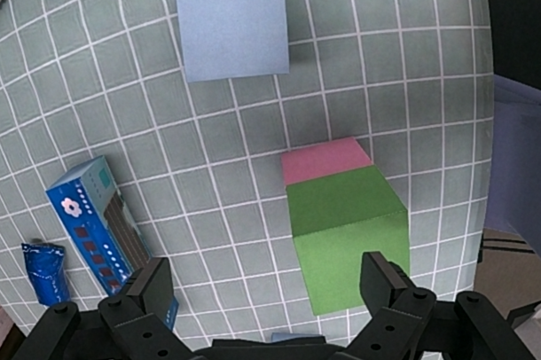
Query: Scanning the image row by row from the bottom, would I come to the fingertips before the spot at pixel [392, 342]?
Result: No.
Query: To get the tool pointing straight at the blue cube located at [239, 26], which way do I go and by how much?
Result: 1.6cm to the left and 12.7cm up, then it's aligned.
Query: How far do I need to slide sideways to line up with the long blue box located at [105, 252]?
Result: 15.5cm to the left, more or less.
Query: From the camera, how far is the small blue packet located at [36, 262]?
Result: I'd say 35.9cm.
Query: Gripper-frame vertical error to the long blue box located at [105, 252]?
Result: For the arm to point straight at the long blue box located at [105, 252], its up/down shift in the gripper's frame is 5.6cm down.
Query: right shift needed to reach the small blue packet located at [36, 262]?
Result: no
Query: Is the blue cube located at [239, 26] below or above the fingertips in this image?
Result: The blue cube located at [239, 26] appears above the fingertips in the image.
